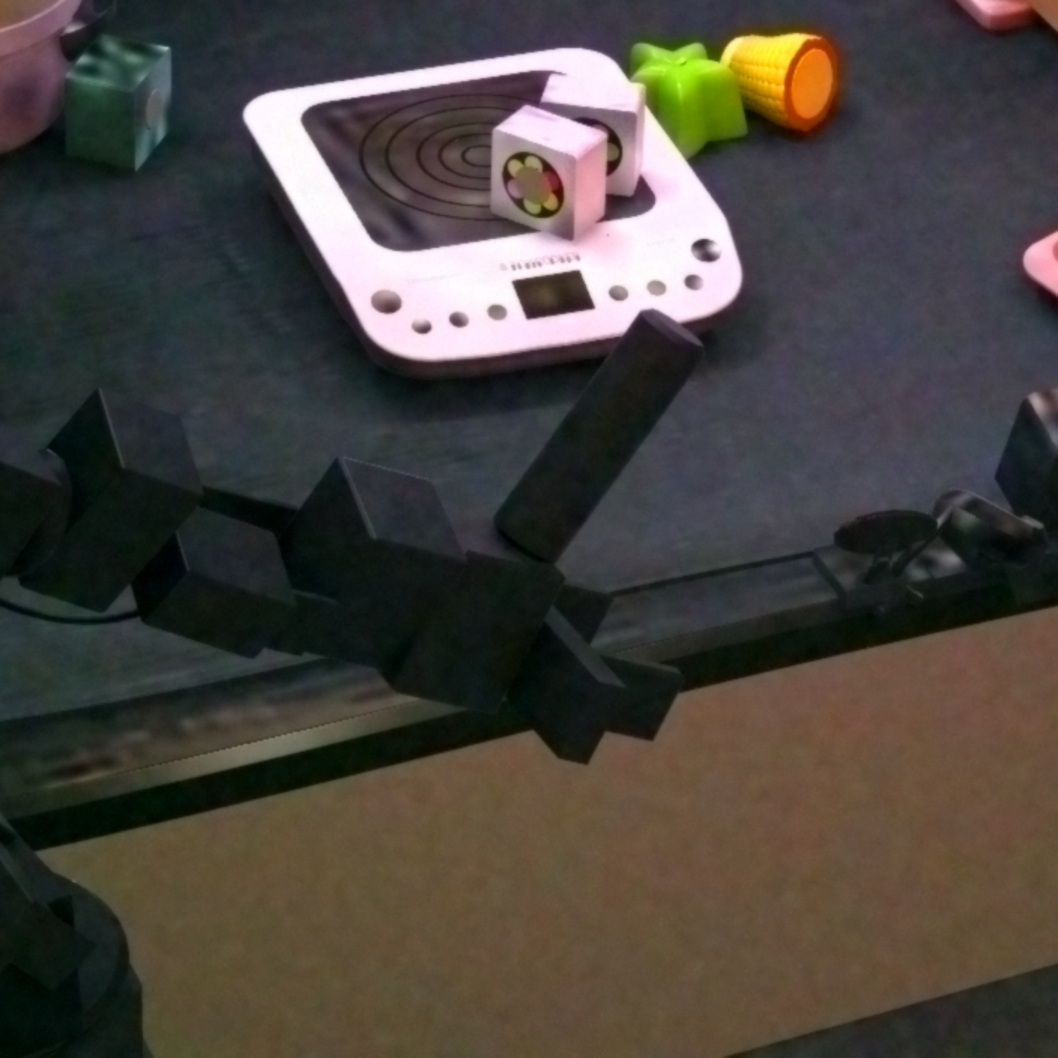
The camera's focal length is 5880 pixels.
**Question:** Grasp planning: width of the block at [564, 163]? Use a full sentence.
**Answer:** A grasp on the block at [564, 163] requires a jaw opening of about 5 centimeters.

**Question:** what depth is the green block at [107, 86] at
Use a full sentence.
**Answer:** In camera coordinates, the green block at [107, 86] has a depth of 228 centimeters.

